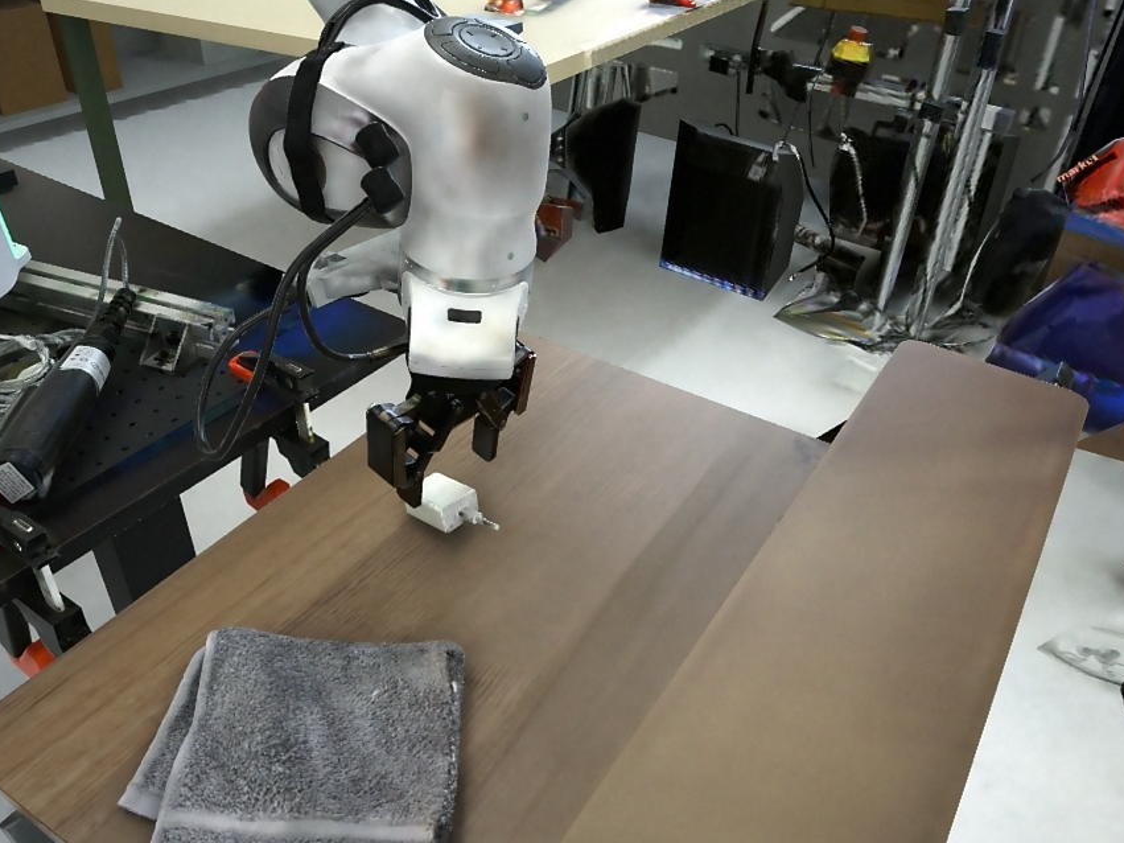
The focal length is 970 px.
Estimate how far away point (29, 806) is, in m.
0.574
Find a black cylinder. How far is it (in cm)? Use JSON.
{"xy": [31, 439], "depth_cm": 75.4}
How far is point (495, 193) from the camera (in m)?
0.554
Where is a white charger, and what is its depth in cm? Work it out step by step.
Position in the image: (448, 509)
Endpoints: (444, 532), (467, 486)
Apparent size = √((467 - 444)² + (532 - 486)²) = 51 px
Actual size ≈ 4.2 cm
Distance from the camera = focal length × actual size / apparent size = 970 × 4.2 / 51 = 79.9 cm
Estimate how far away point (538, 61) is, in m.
0.548
